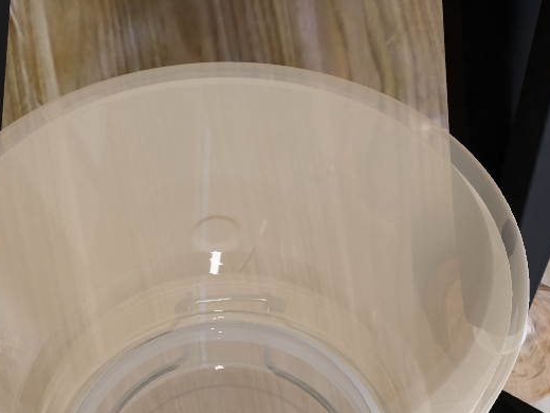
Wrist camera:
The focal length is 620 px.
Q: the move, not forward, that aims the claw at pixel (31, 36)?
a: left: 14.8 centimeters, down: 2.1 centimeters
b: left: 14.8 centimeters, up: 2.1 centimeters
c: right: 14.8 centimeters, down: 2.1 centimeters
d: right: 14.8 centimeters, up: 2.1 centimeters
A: b: left: 14.8 centimeters, up: 2.1 centimeters
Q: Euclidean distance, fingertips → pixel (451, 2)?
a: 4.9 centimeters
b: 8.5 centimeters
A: b: 8.5 centimeters
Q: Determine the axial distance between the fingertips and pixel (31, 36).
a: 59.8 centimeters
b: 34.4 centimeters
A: b: 34.4 centimeters
